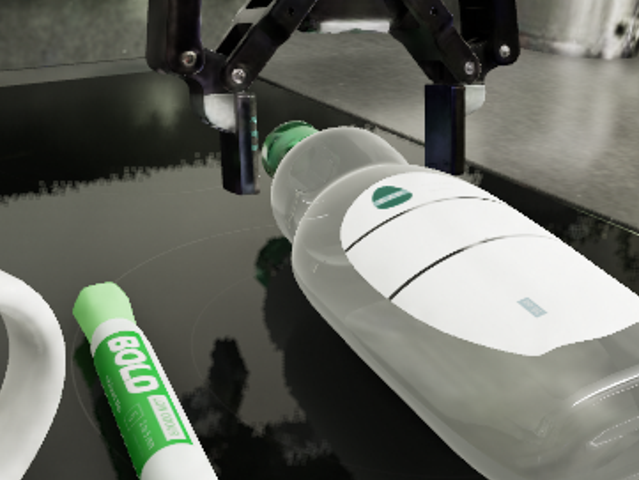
Compute the depth of the clear bottle at <383, 243> in camera coordinates. Give it in mm. -> 331
Tell me the distance between the camera and the green marker at <153, 415>. Give it in mm. -> 276
Range to the point at <563, 124> in mm? -> 643
how far is it the point at <408, 301> to the green marker at <153, 415>
Give it in mm. -> 83
depth from camera for the point at <471, 289>
Give it in mm. -> 298
Does the point at <68, 280> lie beyond 600 mm of the camera? (yes/no) -> no
